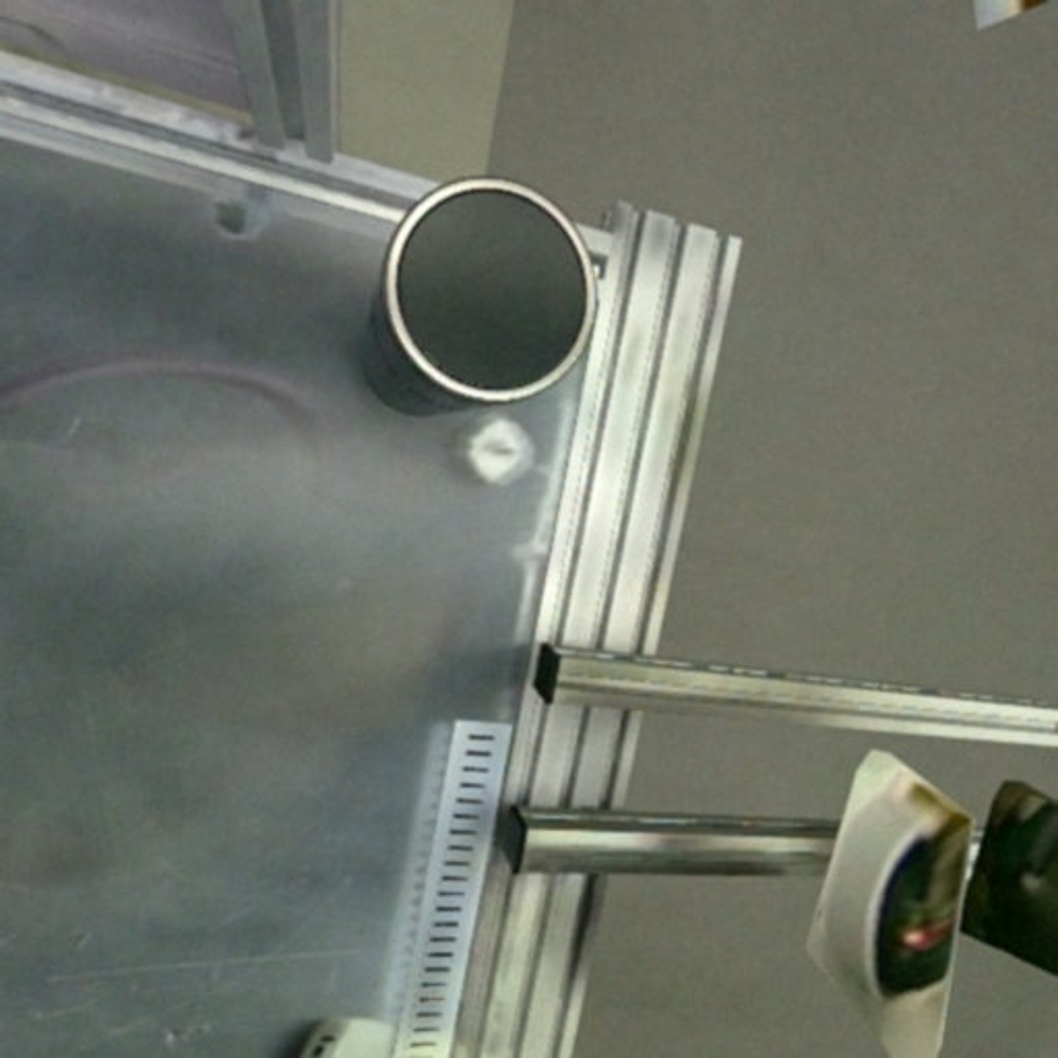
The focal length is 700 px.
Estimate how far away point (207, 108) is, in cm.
103.1
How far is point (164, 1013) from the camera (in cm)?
42.9
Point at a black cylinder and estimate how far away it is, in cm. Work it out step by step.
Pixel: (430, 333)
Edges: (456, 410), (518, 181)
Apparent size = √((518 - 456)² + (410 - 181)²) = 237 px
Physical size ≈ 7.4 cm
Depth = focal length × physical size / apparent size = 700 × 7.4 / 237 = 21.9 cm
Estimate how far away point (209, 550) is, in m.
0.401
